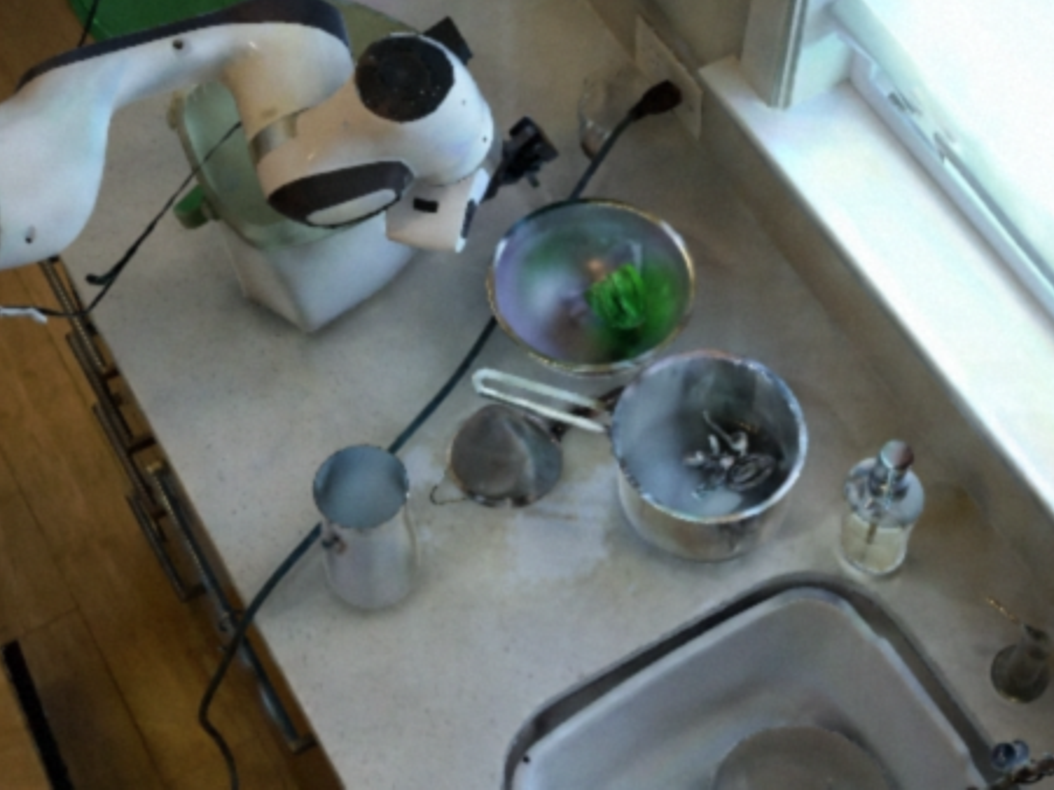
How far back from the lens is the steel pot seen at (720, 377), in cm? 181 cm.
How far from the camera would you say the tall steel cup seen at (389, 569) is, in cm? The tall steel cup seen at (389, 569) sits about 170 cm away.
Please tell me the depth of the clear soap dispenser seen at (865, 550) as seen from the camera. I need it in cm. It's 174 cm away.
How far should the jaws open to grab the tall steel cup seen at (389, 569), in cm? Looks like 8 cm.
